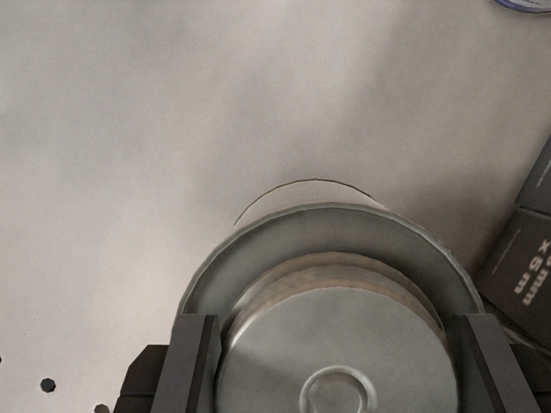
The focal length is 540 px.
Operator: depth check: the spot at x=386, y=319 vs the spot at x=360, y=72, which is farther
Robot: the spot at x=360, y=72
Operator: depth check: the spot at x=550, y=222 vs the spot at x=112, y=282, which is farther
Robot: the spot at x=112, y=282
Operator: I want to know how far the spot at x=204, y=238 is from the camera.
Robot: about 225 mm
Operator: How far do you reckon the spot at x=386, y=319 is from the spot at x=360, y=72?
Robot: about 146 mm
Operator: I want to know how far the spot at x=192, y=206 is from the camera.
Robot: about 224 mm
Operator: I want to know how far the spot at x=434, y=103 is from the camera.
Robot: about 215 mm
